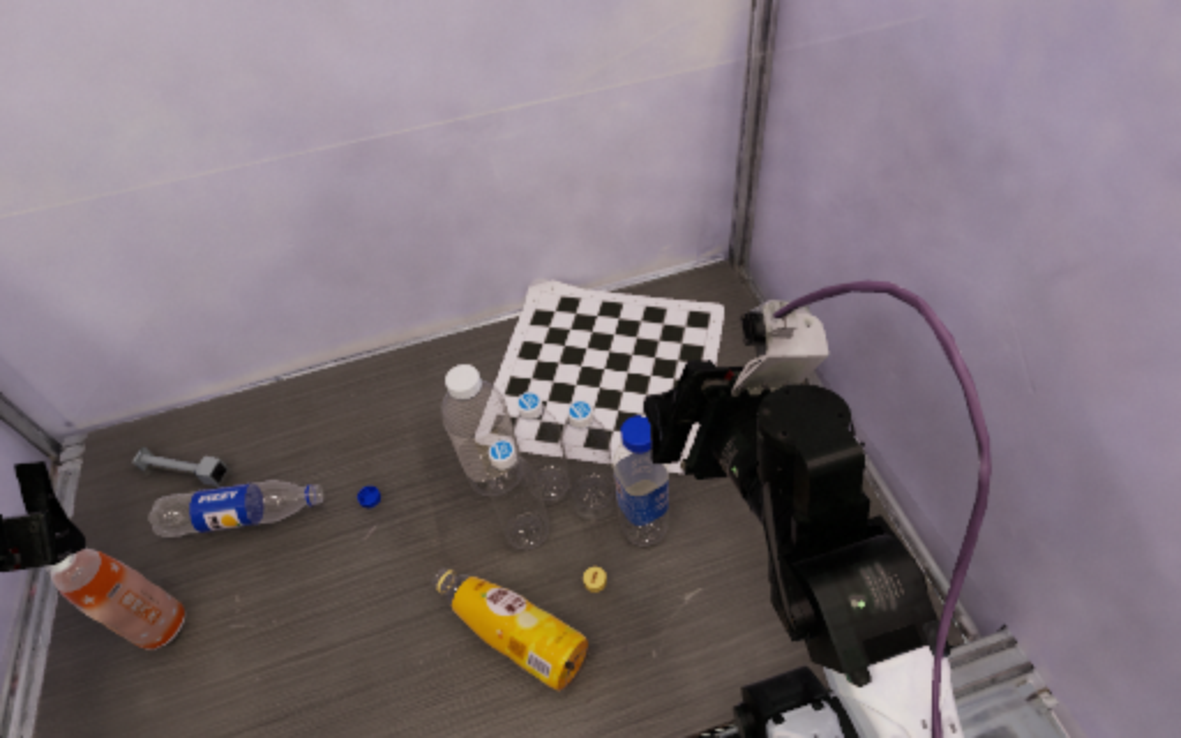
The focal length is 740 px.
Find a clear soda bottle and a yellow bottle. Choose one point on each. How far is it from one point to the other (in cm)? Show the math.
Clear soda bottle: at (204, 513), depth ≈ 101.1 cm
Yellow bottle: at (497, 614), depth ≈ 87.6 cm
Difference across the image ≈ 42.5 cm
Depth difference = 101.1 - 87.6 = 13.5 cm
Distance = √(difference across the image² + depth difference²) = √(42.5² + 13.5²) = 44.6 cm
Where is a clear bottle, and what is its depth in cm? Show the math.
Location: (647, 496)
Edges: (616, 493), (668, 493)
Size in pixels = 668 - 616 = 52 px
True size ≈ 6.3 cm
Depth = focal length · true size / size in pixels = 740 · 6.3 / 52 = 89.7 cm
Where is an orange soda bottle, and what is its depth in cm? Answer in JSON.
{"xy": [134, 616], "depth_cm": 88.8}
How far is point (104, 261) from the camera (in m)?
1.01
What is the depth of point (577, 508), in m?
1.03
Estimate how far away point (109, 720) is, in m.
0.90
